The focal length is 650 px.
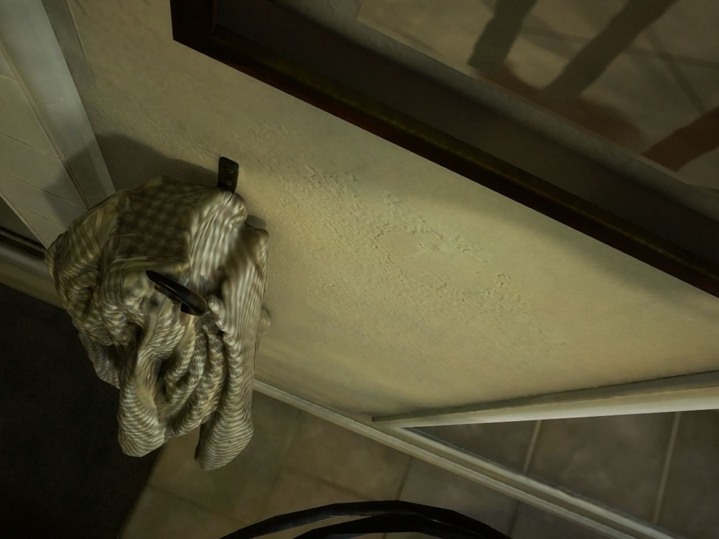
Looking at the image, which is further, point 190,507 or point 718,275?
point 190,507

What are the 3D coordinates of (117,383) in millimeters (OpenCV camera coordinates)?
(-322, 152, 870)

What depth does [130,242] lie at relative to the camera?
1.275 feet

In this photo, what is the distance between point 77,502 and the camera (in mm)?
1479

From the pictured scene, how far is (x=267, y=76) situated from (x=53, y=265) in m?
0.323

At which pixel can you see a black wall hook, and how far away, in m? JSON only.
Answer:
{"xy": [194, 302], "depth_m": 0.372}

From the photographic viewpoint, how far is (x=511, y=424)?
136.4 cm

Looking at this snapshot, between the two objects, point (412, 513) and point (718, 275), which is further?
point (718, 275)

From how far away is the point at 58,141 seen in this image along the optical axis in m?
0.435

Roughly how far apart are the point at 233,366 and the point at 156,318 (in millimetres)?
112

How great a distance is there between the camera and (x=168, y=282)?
35.9cm

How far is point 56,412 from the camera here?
151.5 cm

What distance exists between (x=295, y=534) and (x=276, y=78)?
1.500 meters

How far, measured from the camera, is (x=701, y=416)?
1.463m

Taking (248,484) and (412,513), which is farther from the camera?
(248,484)

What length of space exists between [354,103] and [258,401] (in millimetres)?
1454

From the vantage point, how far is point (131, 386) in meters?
0.481

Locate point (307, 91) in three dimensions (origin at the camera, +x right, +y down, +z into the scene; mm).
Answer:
(-20, -69, 252)

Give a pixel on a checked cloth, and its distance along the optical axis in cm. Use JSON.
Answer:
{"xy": [127, 238], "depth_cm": 39.0}
